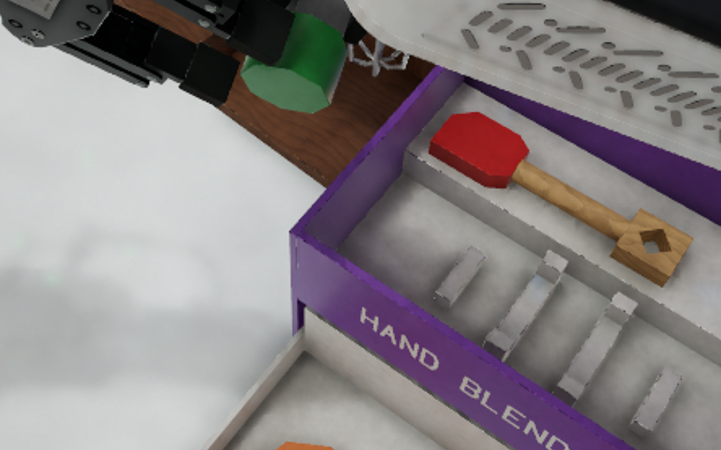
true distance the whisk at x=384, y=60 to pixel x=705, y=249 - 19.3 centimeters
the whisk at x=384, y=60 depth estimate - 52.1 centimeters
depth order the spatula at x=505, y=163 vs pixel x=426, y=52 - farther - the spatula at x=505, y=163
